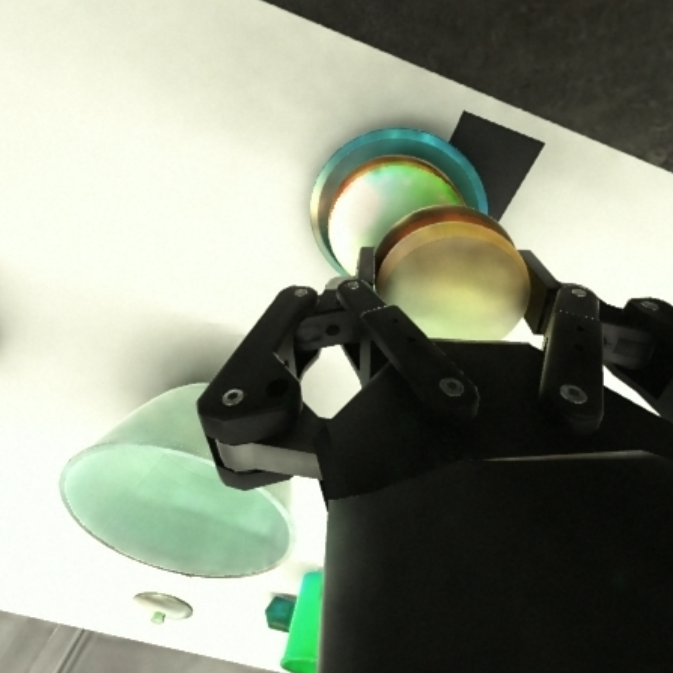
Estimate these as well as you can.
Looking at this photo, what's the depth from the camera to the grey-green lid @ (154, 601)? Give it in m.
0.602 metres
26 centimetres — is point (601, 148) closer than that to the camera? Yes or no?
yes
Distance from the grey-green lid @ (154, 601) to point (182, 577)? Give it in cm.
9.0 centimetres
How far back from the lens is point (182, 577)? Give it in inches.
21.9 inches
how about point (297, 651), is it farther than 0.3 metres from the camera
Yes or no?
yes
